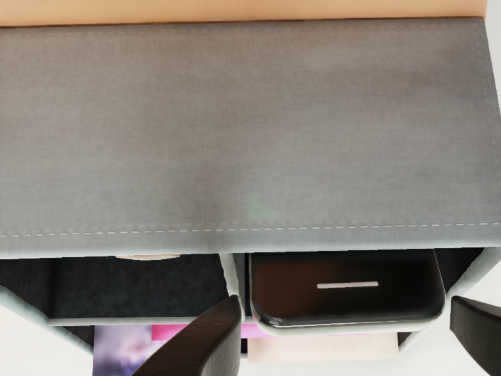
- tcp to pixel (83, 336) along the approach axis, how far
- 6.8cm
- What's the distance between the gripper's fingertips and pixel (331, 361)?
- 14.2cm
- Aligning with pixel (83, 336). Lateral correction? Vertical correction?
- 12.6cm left, 3.6cm down
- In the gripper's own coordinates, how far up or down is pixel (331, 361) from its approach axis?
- 7.5cm down
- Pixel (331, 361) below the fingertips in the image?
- yes
